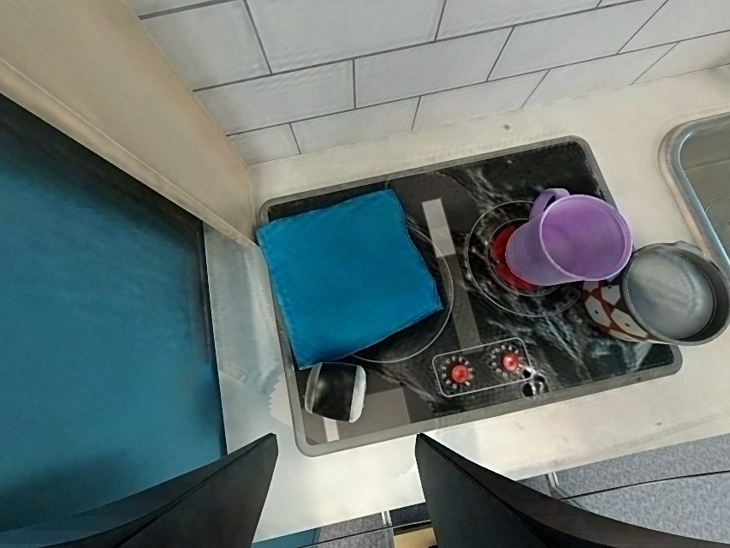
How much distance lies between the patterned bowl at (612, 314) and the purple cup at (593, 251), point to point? 4.4 centimetres.
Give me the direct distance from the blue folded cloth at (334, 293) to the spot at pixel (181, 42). 15.7 centimetres.
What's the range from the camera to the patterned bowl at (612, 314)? 17.8 centimetres.
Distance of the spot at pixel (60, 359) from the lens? 9.5 centimetres.
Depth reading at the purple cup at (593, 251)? 17.3 centimetres.
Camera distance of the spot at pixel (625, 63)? 21.2 centimetres.
